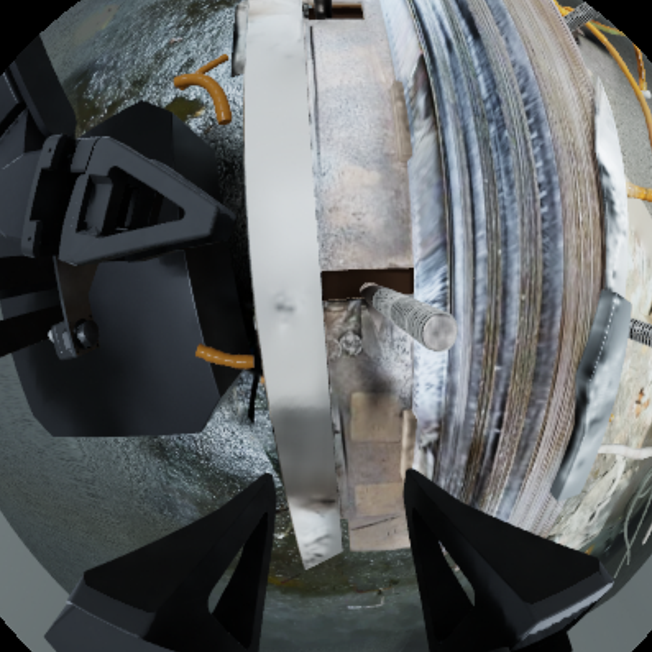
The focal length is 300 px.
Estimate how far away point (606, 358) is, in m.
0.07
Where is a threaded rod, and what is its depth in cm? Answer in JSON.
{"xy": [439, 337], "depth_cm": 7.6}
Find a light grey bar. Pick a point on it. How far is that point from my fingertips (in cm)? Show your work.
Where the fingertips would meet: pixel (339, 485), depth ≈ 10.0 cm
Light grey bar: pixel (271, 27), depth ≈ 9.8 cm
Ahead = object depth - fingertip depth = 9.8 - 10.0 = -0.2 cm
Right of the fingertips ≈ -3.9 cm
Down from the fingertips ≈ -24.2 cm
Distance = √(ahead² + right² + down²) = √((-0.2)² + (-3.9)² + (-24.2)²) = 24.5 cm
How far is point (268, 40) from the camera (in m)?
0.10
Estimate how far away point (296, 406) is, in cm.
16.1
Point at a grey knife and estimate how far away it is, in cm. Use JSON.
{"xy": [598, 352], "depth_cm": 6.8}
